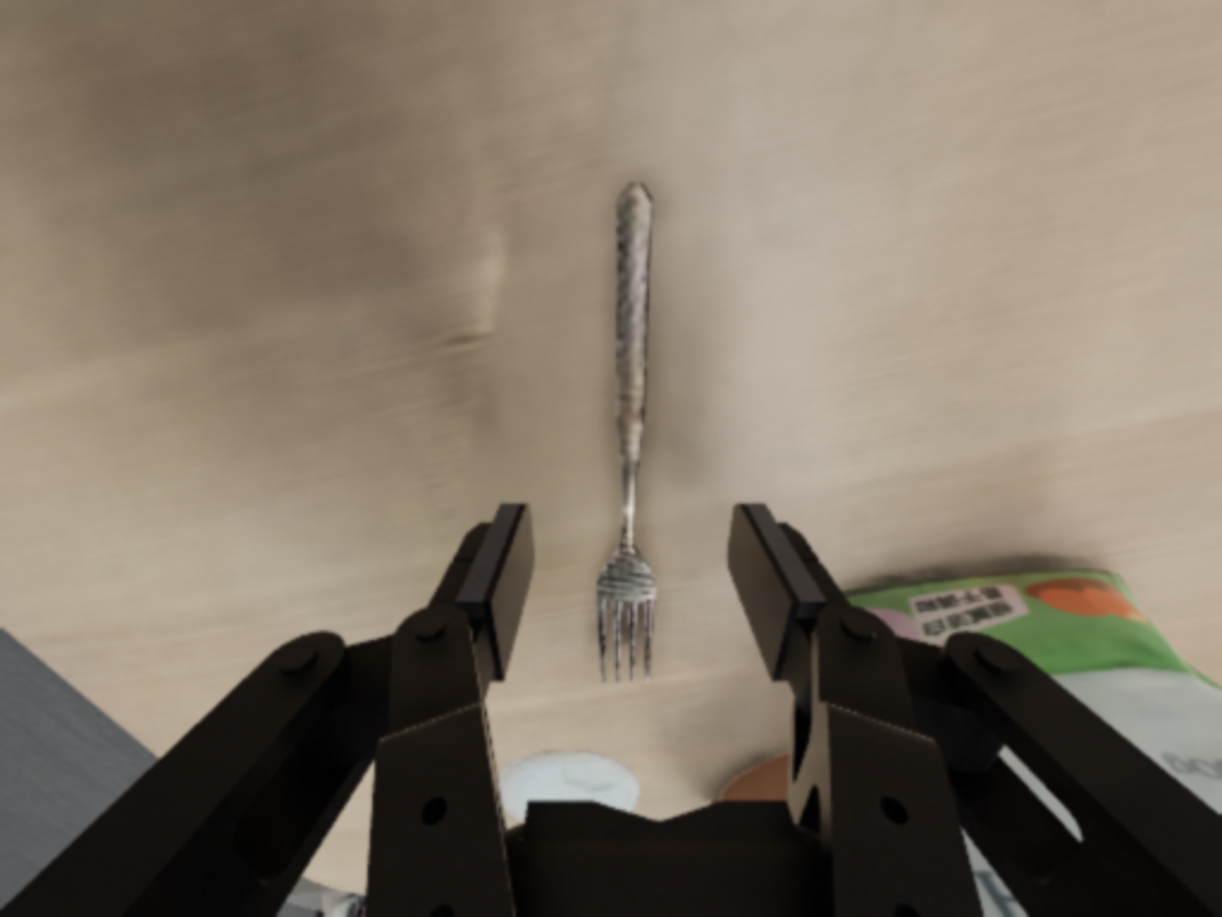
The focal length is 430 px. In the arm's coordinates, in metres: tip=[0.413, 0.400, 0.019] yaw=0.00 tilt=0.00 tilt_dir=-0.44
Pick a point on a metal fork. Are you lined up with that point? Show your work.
Metal fork: pixel (628, 581)
Spot straight below the gripper: (627, 481)
Offset right in the image: about 0.002 m
Offset up in the image: about -0.046 m
Image right, in the arm's axes = (cos(yaw), sin(yaw)) = (cos(0.00), sin(0.00)) = (1.000, 0.000)
Image up, in the arm's axes = (-sin(yaw), cos(yaw)) = (0.000, 1.000)
Move = offset right * image right + offset up * image up = 0.002 * (1.000, 0.000) + (-0.046) * (0.000, 1.000) = (0.002, -0.046) m
Target = tip + move = (0.413, 0.400) + (0.002, -0.046) = (0.415, 0.354) m
Distance to move = sqrt(0.002^2 + (-0.046)^2) = 0.046 m
Lined up (within 0.02 m)? 0.046 >= 0.02, so no
